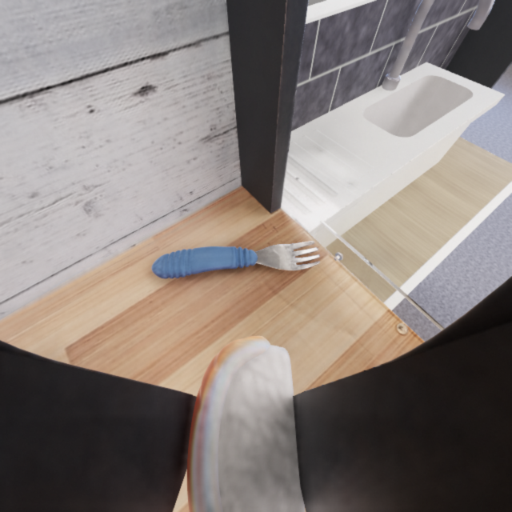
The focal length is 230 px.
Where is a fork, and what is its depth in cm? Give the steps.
Position in the image: (230, 260)
Edge pixels: (152, 265), (303, 255)
Span in pixels = sqrt((303 - 152)**2 + (265 - 255)**2) = 151 px
True span ~ 12.2 cm
Depth = focal length * true span / span in pixels = 230 * 12.2 / 151 = 18.6 cm
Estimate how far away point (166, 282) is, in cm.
18.3
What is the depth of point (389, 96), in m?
0.315
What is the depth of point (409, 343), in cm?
16.0
